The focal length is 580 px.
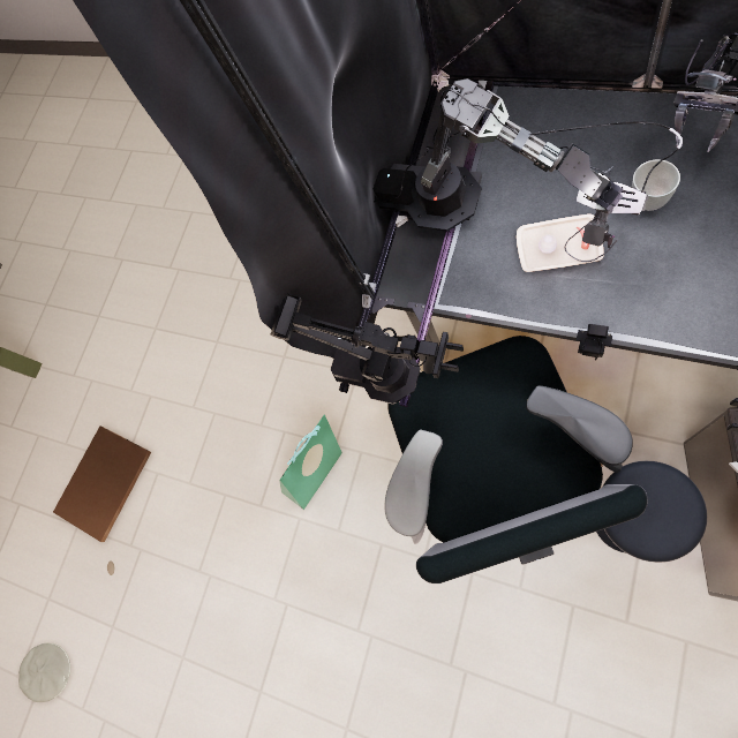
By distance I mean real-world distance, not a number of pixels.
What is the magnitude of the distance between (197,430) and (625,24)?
2.08 metres

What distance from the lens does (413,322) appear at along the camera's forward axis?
2014 millimetres

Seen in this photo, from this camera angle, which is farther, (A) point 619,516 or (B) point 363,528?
(B) point 363,528

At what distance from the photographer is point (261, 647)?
7.148 feet

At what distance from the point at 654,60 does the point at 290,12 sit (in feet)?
3.37

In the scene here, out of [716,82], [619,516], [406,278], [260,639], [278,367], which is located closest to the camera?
[619,516]

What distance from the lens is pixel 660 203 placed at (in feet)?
4.75

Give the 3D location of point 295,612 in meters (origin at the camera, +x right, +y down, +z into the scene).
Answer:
(-0.275, 0.916, 2.184)

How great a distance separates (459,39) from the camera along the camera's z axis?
1.66 metres

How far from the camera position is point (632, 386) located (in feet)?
6.95

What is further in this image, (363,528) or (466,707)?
(363,528)

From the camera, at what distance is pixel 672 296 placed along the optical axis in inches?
56.28

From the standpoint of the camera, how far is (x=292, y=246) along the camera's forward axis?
123.7cm

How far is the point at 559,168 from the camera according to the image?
3.988ft

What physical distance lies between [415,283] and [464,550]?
28.99 inches

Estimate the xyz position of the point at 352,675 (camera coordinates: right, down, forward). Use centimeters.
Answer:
(-5.9, 108.9, 206.8)

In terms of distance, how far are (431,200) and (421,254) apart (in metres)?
0.16
